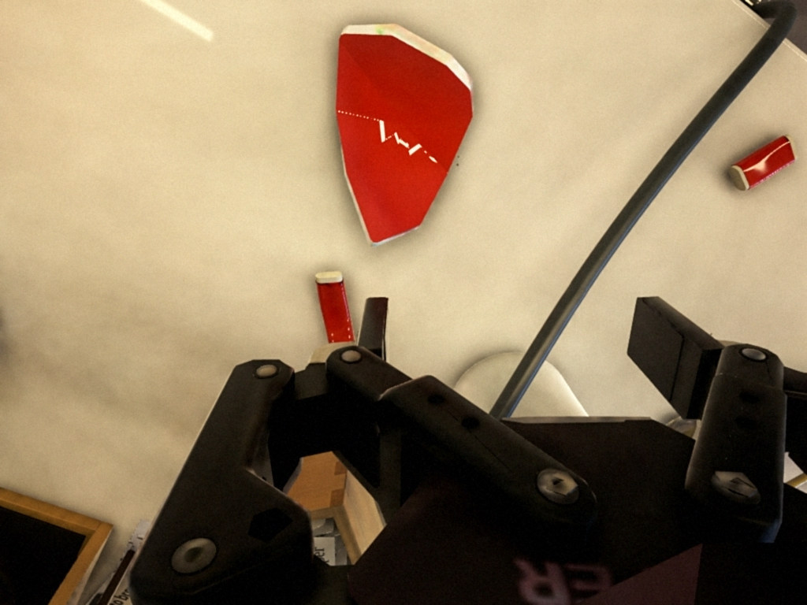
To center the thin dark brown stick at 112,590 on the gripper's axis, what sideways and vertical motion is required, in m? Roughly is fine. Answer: 0.23 left, then 0.23 down
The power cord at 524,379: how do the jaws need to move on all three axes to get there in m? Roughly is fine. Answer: 0.02 right, then 0.04 down, then 0.02 forward
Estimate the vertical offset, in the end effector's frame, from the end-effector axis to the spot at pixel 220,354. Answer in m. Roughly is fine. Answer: 0.08 down
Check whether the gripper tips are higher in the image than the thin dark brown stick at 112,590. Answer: yes
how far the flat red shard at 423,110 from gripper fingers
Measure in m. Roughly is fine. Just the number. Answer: 0.13
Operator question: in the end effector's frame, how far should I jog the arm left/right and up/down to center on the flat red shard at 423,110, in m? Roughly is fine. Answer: 0.02 left, then 0.06 up
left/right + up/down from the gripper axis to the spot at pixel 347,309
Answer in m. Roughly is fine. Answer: 0.07 left, then 0.05 down
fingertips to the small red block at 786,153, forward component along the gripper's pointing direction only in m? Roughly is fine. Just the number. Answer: 0.11
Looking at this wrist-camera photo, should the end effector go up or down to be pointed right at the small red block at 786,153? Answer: up
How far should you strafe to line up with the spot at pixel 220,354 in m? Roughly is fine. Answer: 0.15 left
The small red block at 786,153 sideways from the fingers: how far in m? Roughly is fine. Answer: 0.17 right
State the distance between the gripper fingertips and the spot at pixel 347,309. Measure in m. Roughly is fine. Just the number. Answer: 0.14
